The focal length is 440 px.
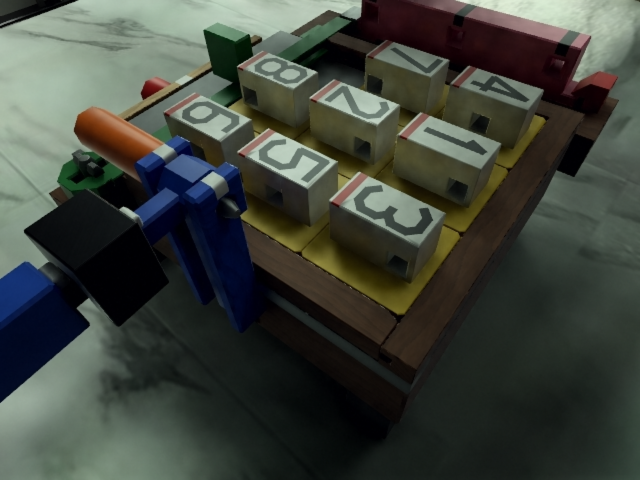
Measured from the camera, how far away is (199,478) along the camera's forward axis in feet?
0.692

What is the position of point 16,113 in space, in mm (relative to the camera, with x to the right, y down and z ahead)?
(-282, -117, 409)

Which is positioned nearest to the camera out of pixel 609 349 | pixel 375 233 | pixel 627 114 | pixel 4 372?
pixel 4 372

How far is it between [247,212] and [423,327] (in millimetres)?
87

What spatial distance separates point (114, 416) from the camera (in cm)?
23.1

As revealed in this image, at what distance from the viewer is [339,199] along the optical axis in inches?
6.39

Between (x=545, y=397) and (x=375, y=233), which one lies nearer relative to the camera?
(x=375, y=233)

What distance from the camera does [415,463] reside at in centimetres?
21.2

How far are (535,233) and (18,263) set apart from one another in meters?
0.351

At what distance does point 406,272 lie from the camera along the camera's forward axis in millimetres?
162

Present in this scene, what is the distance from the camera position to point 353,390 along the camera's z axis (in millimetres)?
195

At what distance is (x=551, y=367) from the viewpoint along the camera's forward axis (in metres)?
0.240

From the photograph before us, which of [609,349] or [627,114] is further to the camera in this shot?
[627,114]

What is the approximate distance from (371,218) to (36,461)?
0.678 ft

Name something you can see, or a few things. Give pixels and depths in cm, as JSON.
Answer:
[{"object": "tile", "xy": [358, 247], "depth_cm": 17.0}, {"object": "black angular block", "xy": [112, 239], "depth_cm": 11.3}, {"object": "box", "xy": [406, 367], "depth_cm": 14.6}]

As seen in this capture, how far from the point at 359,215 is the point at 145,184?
7.3cm

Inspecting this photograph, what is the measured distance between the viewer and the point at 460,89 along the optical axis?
207mm

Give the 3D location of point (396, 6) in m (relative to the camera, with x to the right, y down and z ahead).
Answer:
(0.048, -0.147, 0.277)
